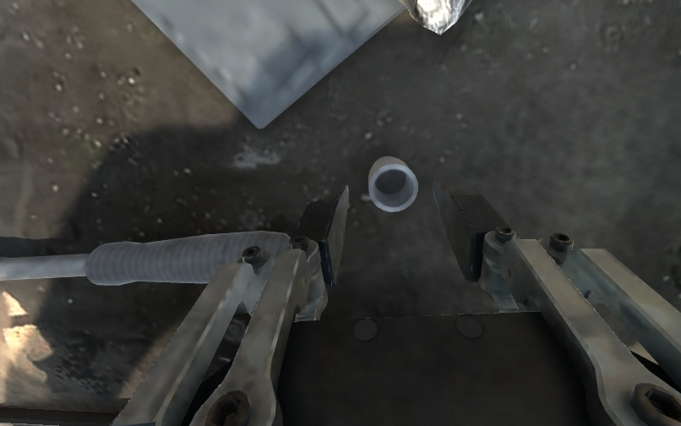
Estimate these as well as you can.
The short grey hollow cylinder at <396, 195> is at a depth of 15.5 cm.
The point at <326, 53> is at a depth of 14.5 cm.
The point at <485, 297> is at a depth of 7.7 cm.
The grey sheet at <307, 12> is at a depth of 13.9 cm.
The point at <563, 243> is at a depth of 6.1 cm.
